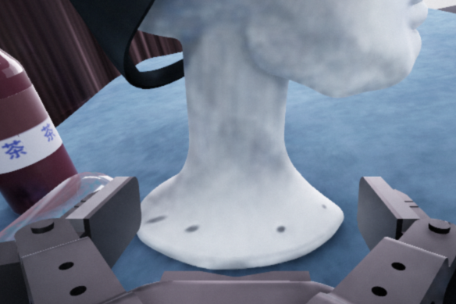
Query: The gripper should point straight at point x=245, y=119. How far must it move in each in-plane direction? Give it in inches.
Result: 0.2 to the left / 0.8 up
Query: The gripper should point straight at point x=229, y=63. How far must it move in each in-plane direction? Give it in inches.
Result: 0.5 to the left / 2.0 up
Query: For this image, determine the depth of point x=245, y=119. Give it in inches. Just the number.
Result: 7.5
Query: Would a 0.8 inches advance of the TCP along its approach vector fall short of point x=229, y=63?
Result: yep
